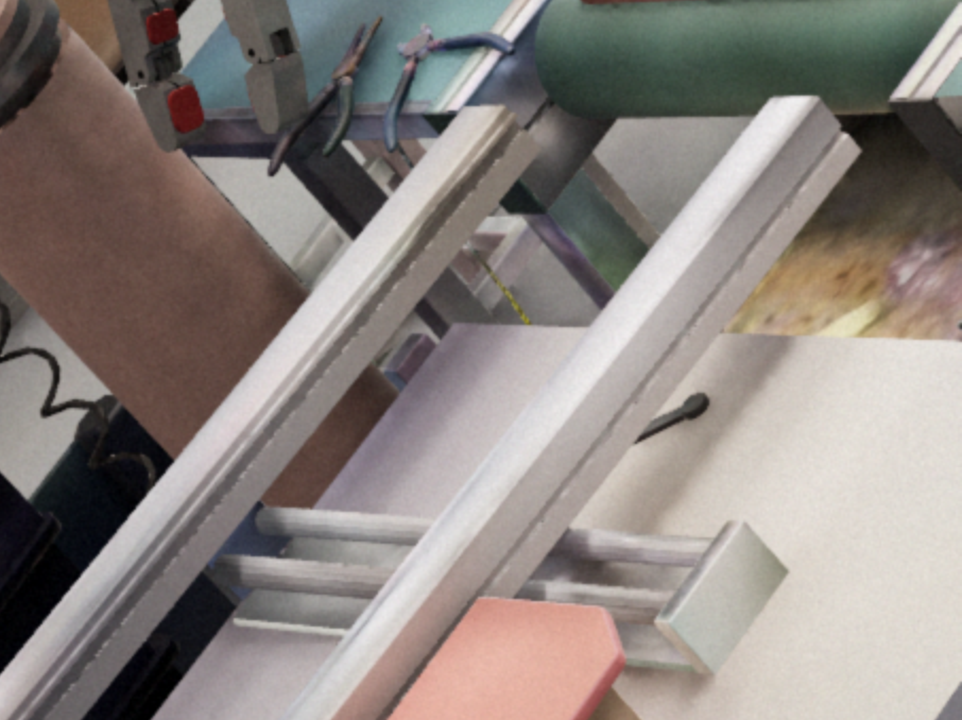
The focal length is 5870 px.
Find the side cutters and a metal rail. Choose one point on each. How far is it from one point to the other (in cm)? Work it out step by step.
Side cutters: pixel (410, 54), depth ≈ 408.0 cm
Metal rail: pixel (370, 294), depth ≈ 384.6 cm
Difference across the image ≈ 17.7 cm
Depth difference = 408.0 - 384.6 = 23.4 cm
Total distance = √(difference across the image² + depth difference²) = √(17.7² + 23.4²) = 29.3 cm
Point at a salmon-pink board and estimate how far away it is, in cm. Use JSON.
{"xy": [470, 695], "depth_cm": 340.6}
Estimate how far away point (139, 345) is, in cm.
421.2
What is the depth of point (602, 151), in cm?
545.1
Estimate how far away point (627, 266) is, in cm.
406.5
